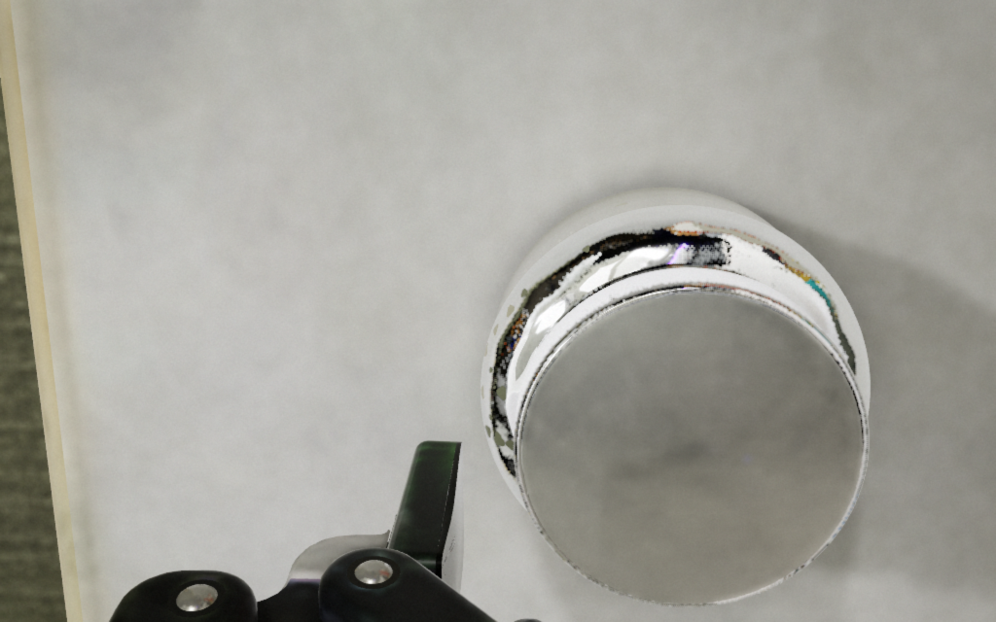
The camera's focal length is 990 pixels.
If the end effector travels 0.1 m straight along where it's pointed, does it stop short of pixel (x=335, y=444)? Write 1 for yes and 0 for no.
0
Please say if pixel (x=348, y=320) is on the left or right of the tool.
left
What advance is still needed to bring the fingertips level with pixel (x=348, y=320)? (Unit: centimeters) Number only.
7.3
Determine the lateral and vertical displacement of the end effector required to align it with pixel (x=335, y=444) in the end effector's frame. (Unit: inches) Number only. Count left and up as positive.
[3.3, -1.2]
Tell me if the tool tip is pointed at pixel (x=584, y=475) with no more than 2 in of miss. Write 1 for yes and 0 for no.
1
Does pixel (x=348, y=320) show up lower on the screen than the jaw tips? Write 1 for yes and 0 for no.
0
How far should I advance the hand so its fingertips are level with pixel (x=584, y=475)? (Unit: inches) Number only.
0.3
